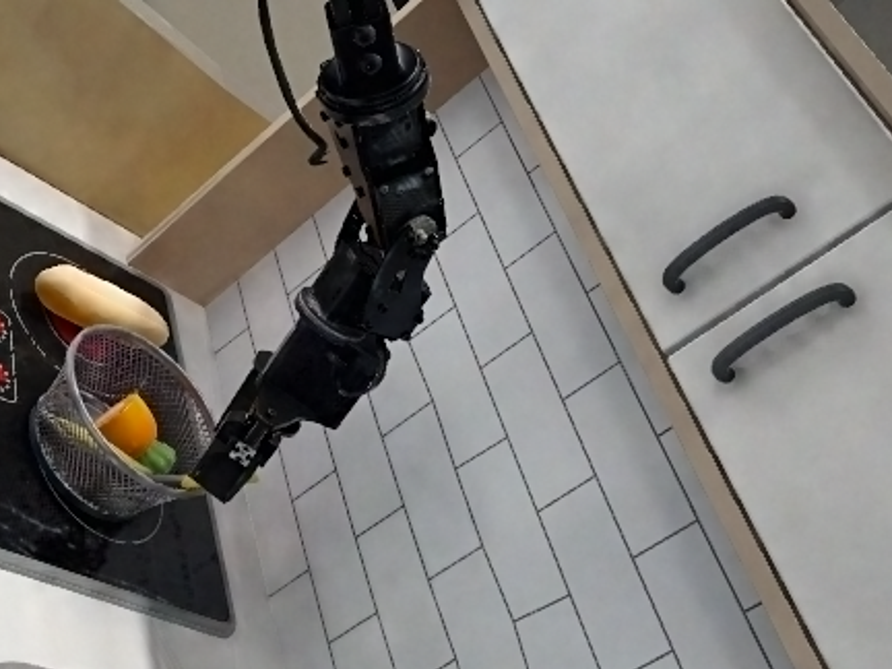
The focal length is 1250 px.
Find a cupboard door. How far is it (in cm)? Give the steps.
Position in the image: (713, 131)
Edges: (573, 179), (806, 27)
Span in pixels = sqrt((806 - 573)^2 + (179 - 27)^2) = 278 px
Physical span ≈ 12.6 cm
Distance = focal length * physical span / span in pixels = 1250 * 12.6 / 278 = 56.7 cm
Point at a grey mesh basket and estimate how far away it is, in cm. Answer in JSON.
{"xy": [89, 484], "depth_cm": 68.2}
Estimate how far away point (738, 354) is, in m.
0.516
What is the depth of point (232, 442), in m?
0.614
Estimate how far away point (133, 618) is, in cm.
65.5
